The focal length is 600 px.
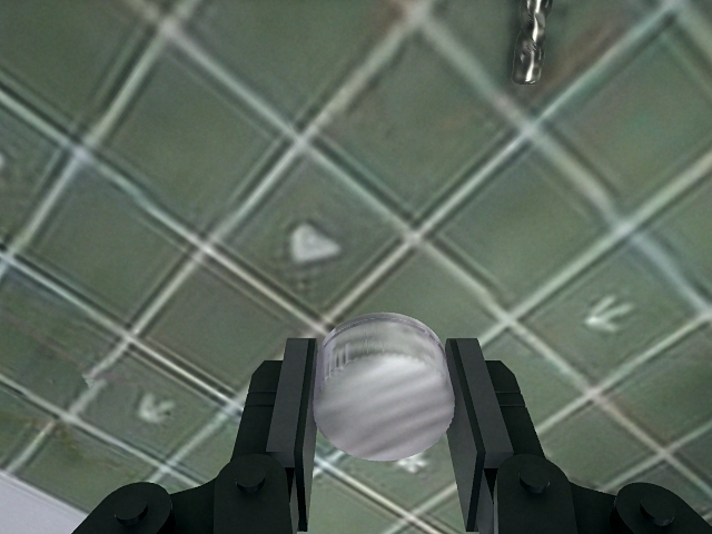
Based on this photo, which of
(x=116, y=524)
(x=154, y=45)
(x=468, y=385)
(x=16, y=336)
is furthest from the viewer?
(x=16, y=336)

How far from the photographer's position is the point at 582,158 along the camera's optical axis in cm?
18.3

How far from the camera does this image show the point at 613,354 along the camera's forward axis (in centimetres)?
22.0

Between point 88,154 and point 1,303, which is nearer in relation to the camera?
point 88,154

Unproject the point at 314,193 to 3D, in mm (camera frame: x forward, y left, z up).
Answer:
(190, 13, 24)

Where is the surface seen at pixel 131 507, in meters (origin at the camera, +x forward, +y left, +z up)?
(0.094, 0.035, -0.038)

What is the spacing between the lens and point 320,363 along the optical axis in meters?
0.133

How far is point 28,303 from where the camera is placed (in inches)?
8.35

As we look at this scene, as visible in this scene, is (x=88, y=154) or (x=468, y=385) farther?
(x=88, y=154)

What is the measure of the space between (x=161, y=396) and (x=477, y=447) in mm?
160

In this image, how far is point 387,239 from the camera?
0.649 feet

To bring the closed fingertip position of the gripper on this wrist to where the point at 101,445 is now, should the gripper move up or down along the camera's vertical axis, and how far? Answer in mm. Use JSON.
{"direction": "down", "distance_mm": 46}

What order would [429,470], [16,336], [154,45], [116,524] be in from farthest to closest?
[429,470] → [16,336] → [154,45] → [116,524]

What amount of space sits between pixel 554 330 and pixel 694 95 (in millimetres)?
88

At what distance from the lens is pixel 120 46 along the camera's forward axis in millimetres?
168

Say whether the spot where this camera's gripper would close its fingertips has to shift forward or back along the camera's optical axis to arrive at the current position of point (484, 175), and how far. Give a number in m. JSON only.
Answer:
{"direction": "forward", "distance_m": 0.047}

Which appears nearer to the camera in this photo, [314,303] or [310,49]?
[310,49]

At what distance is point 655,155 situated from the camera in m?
0.182

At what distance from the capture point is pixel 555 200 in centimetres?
19.0

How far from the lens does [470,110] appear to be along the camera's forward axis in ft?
0.578

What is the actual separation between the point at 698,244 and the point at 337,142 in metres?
0.123

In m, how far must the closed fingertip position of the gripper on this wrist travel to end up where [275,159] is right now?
0.082

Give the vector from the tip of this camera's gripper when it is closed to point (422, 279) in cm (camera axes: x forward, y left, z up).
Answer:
(6.6, -1.7, 2.3)

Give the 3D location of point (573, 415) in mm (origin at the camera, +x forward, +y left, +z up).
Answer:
(235, -86, -58)

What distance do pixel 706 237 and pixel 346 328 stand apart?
13.4 centimetres

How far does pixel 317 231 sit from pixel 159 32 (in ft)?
0.245

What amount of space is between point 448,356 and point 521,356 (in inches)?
3.71
